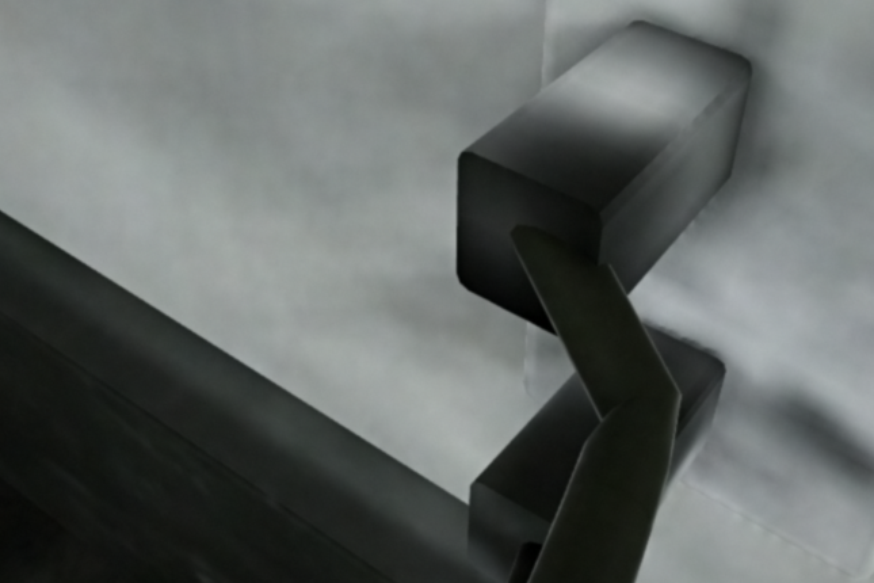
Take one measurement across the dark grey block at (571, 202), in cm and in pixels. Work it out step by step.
Physical size: about 4.2 cm
Edges: (463, 285), (750, 66)
Size in pixels = sqrt((750 - 463)^2 + (285 - 66)^2) = 361 px
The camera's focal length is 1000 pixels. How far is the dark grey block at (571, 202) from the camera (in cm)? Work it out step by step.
Distance = focal length * physical size / size in pixels = 1000 * 4.2 / 361 = 11.6 cm
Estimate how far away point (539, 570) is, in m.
0.077
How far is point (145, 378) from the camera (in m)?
0.238
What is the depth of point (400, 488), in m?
0.221
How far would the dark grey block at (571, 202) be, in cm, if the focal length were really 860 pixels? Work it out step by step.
Distance = focal length * physical size / size in pixels = 860 * 4.2 / 361 = 10.0 cm
